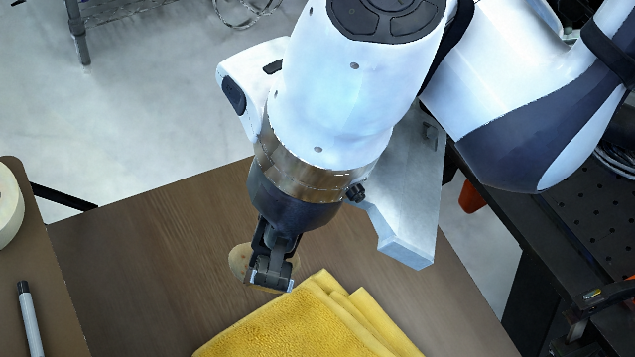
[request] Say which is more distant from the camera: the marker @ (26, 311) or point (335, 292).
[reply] point (335, 292)
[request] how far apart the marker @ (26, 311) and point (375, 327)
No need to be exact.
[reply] 35 centimeters
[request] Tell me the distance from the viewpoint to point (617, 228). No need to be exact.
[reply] 104 centimeters
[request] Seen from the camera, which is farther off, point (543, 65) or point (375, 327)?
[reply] point (375, 327)
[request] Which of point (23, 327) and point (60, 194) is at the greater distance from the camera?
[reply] point (60, 194)
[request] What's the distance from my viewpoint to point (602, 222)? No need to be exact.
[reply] 104 centimeters
